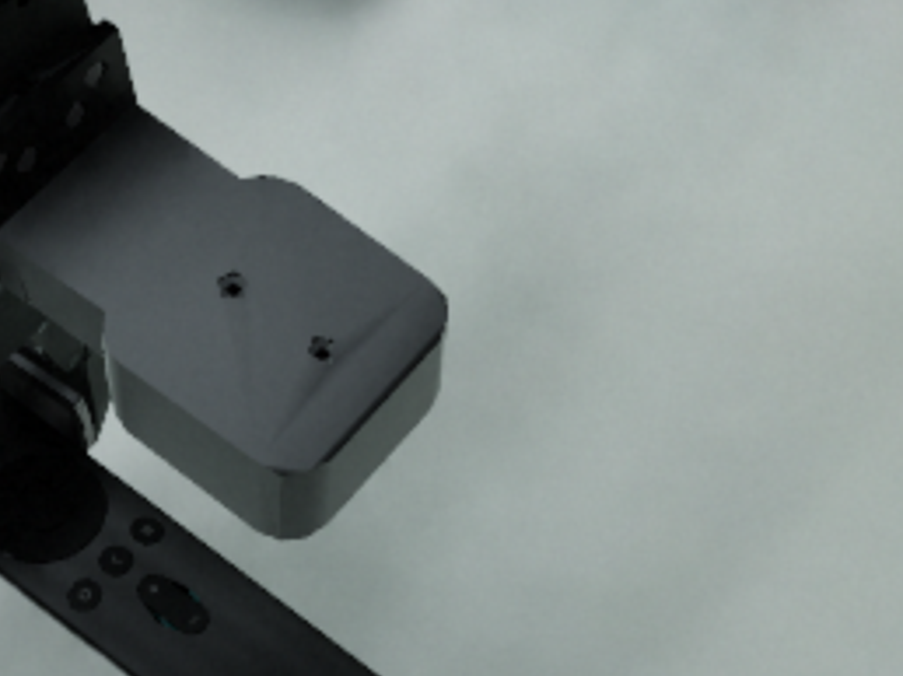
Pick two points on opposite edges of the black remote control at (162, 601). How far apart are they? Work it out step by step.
True size ~ 3.6 cm
Edges: (113, 665), (206, 545)
Size in pixels = sqrt((206 - 113)**2 + (665 - 545)**2) = 152 px
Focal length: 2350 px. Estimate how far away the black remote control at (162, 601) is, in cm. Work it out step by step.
Distance from the camera = focal length * true size / size in pixels = 2350 * 3.6 / 152 = 55.7 cm
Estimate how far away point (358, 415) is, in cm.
40.3
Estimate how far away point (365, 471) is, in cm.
42.2
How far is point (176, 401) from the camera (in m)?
0.40
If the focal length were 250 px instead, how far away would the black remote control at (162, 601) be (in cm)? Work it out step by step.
Distance from the camera = focal length * true size / size in pixels = 250 * 3.6 / 152 = 5.9 cm
